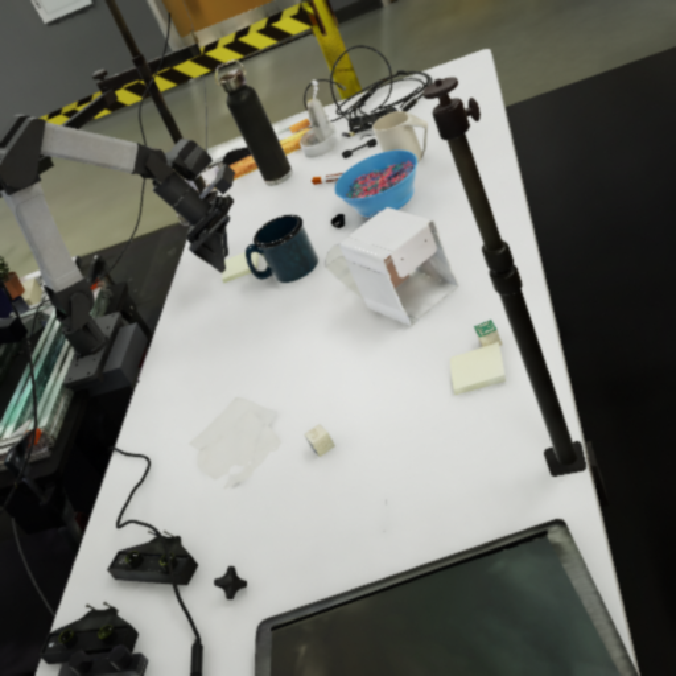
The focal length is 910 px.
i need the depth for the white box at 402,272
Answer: 1.45 m
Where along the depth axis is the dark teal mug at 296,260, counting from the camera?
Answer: 1.73 m
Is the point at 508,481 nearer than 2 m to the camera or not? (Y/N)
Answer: Y
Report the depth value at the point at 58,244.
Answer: 1.63 m
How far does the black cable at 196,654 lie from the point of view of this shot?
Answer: 1.11 m
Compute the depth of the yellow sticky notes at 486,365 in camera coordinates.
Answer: 1.33 m
